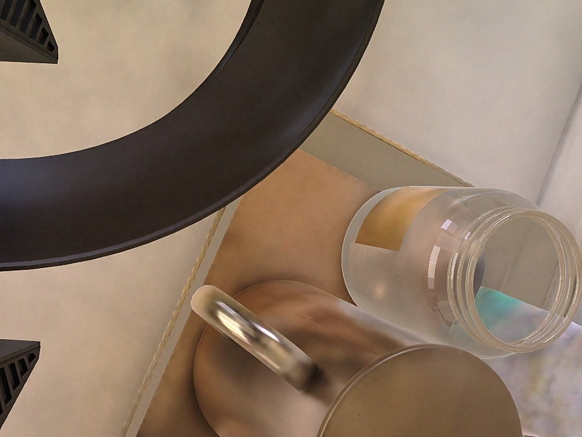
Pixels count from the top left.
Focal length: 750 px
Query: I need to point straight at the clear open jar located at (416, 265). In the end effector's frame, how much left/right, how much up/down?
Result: Shift 13.0 centimeters right and 2.9 centimeters down.
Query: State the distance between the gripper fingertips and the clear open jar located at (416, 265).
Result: The gap is 25.7 centimeters.
